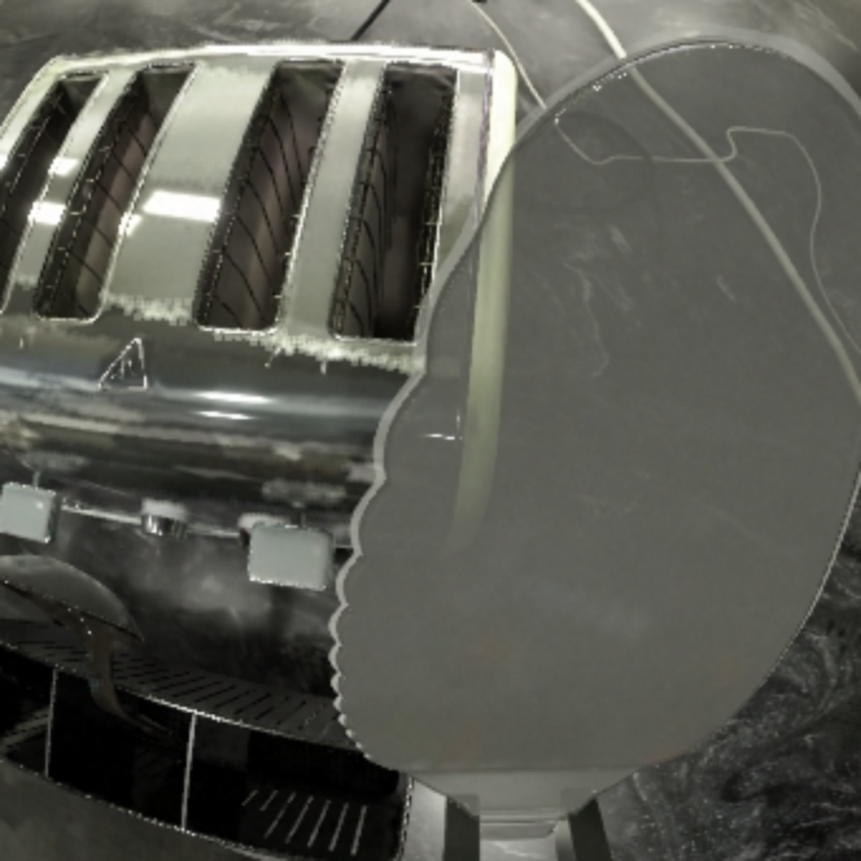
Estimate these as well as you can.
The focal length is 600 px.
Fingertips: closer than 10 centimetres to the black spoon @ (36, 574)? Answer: No
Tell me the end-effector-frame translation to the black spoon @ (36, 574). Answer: Left by 13.8 centimetres, up by 4.6 centimetres and forward by 2.5 centimetres
